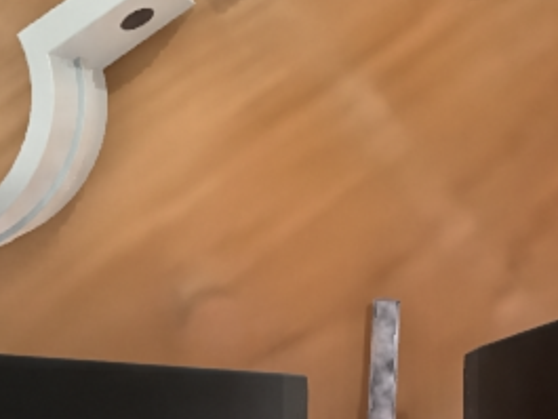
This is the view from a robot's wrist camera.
How far is the white plastic clamp @ (76,137) from where the picture was taken? (Unit: cm) Looks like 10.0 centimetres.
Distance of pixel (556,405) from camera < 5 centimetres? yes
Distance of pixel (76,125) relative to the white plastic clamp @ (76,137)? (Unit: cm) I get 0.2 centimetres.
How far off is pixel (5,369) from whoever took this picture? (Unit: cm) Approximately 2.6 centimetres.
What depth does the camera see pixel (76,125) at? (Unit: cm) Looks like 10.0 centimetres.
What's the straight distance from pixel (556,405) over to pixel (5,369)? (Unit: cm) About 2.9 centimetres, straight-line.
Report the depth value at pixel (506,371). (Unit: cm) It's about 4.7 centimetres away.
Please tell me the depth of pixel (28,367) as seen from the camera. (Unit: cm) About 2.8 centimetres from the camera.
